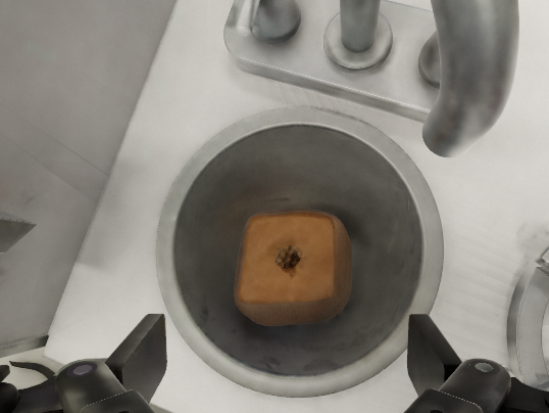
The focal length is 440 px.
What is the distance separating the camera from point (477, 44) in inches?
4.12

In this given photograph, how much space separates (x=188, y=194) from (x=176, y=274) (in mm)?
48

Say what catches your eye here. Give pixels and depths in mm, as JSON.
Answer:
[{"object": "tap spout", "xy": [465, 53], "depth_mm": 107}, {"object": "orange brown block", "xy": [275, 269], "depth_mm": 258}, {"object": "tap knob", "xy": [278, 8], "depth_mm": 230}]

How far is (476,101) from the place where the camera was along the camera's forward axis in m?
0.117

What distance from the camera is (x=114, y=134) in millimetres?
274

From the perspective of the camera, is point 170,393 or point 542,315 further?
point 170,393

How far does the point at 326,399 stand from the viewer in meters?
0.243

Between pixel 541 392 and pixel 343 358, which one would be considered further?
pixel 343 358

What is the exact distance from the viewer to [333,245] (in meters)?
0.263

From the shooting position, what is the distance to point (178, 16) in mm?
288

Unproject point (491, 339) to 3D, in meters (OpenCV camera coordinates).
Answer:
(0.115, 0.071, 0.232)

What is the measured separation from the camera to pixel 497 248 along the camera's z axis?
0.237m

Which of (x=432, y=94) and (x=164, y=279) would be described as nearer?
(x=432, y=94)

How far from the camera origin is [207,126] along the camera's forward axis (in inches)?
10.81

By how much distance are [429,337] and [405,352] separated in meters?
0.118

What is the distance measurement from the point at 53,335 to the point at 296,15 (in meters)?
0.236

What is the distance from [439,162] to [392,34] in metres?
0.075

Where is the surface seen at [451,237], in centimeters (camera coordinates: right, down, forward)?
(9.8, 1.7, 24.2)
